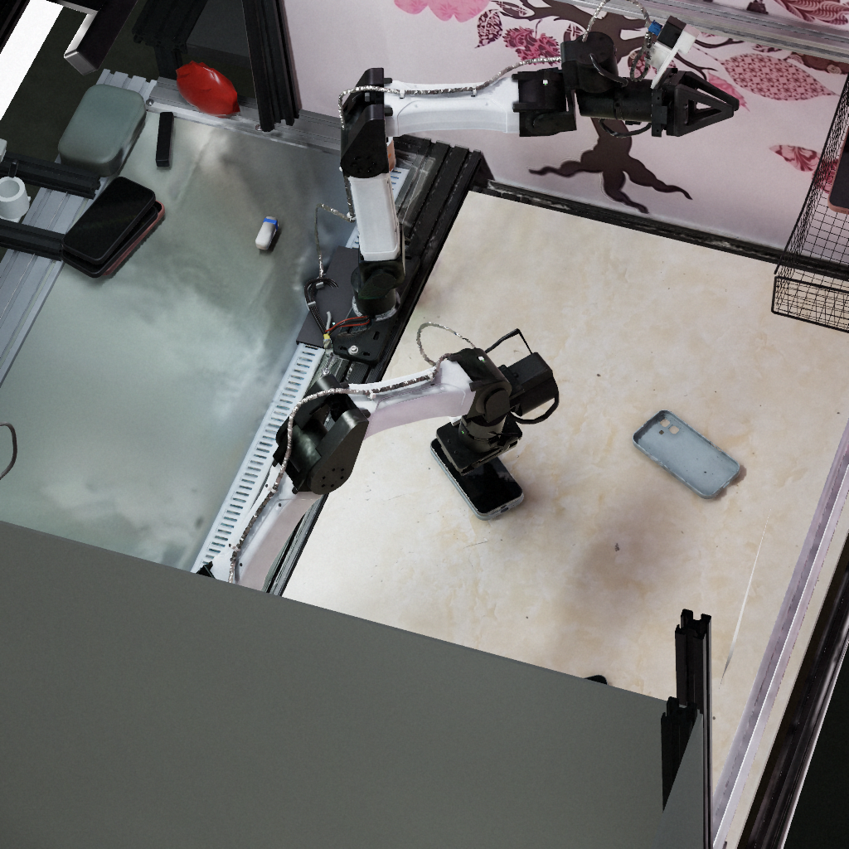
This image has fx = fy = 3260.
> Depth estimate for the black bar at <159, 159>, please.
about 16.0 feet
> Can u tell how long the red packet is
about 0.4 feet
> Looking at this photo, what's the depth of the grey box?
about 16.0 feet
